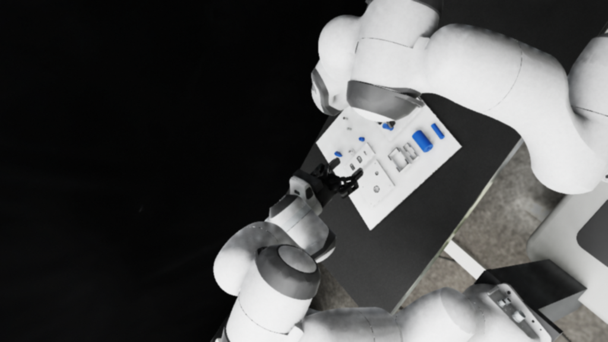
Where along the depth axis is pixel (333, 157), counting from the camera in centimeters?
152
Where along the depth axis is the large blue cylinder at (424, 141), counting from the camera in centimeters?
124
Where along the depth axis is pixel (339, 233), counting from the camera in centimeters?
148
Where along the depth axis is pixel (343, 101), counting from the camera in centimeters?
105
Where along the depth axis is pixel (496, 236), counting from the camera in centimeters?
187
